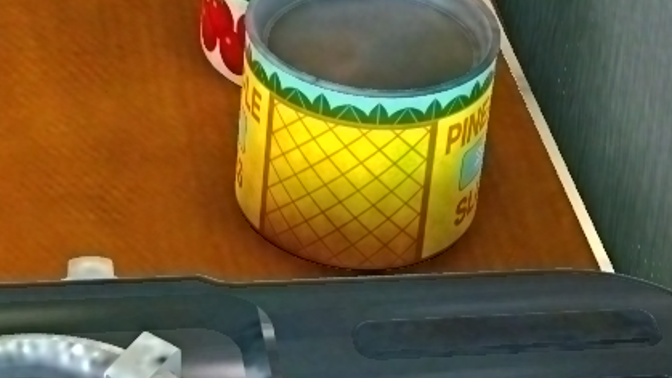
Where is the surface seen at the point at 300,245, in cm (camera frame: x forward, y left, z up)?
(67.1, 0.9, -1.5)

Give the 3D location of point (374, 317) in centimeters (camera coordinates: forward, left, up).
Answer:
(59.0, -0.9, -3.0)

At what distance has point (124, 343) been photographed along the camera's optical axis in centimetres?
57.9

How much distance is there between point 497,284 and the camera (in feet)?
1.98

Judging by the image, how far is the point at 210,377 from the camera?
0.57 metres

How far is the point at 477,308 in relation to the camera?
0.59m

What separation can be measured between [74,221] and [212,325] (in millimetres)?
105

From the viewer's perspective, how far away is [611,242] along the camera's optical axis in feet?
2.35

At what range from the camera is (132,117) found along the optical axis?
721mm

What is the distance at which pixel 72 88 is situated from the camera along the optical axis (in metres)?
0.73

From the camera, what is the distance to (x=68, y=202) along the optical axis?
2.254 feet

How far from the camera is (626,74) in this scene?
0.69 meters

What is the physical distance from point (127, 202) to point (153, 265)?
2.8 centimetres

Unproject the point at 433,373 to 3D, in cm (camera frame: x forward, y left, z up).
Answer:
(57.5, -2.2, -4.2)
